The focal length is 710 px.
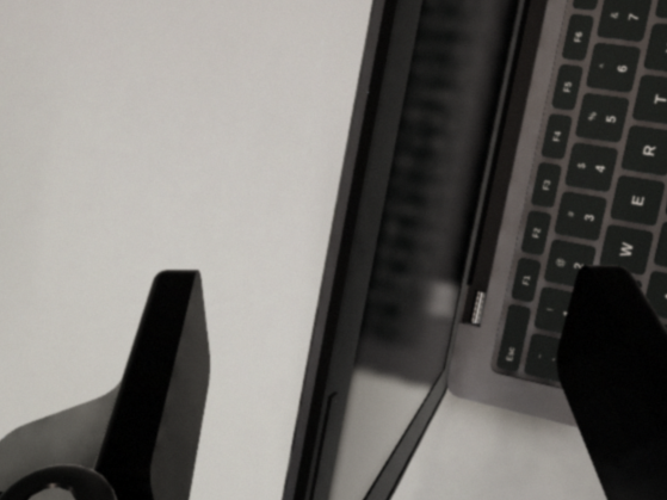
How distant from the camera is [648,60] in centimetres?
26.5

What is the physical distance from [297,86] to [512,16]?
10.1 cm

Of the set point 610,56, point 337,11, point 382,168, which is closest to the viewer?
point 382,168

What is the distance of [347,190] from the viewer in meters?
0.087

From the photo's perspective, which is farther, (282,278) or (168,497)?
(282,278)

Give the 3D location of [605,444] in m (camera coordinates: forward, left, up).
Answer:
(0.095, -0.036, -0.026)

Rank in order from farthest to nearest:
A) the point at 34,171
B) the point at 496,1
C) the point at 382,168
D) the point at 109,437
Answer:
1. the point at 34,171
2. the point at 496,1
3. the point at 382,168
4. the point at 109,437

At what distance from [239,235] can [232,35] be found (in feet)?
0.295

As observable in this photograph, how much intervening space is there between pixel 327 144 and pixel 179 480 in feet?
0.764

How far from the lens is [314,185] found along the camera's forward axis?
0.310 metres

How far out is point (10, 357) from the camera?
354mm

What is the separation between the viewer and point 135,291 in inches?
13.16

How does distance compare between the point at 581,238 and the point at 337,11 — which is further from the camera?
the point at 337,11

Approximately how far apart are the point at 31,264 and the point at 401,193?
0.281 m

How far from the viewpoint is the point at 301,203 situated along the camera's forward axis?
312mm

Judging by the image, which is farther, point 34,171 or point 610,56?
point 34,171

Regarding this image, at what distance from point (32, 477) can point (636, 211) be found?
250 mm

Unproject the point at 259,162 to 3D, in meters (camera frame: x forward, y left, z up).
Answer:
(0.316, 0.033, 0.039)

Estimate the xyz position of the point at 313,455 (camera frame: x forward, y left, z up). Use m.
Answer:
(0.091, 0.003, -0.026)

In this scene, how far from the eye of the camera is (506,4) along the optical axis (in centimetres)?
21.8

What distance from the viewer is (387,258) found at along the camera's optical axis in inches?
4.63

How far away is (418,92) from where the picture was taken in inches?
4.50

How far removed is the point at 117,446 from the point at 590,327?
65mm
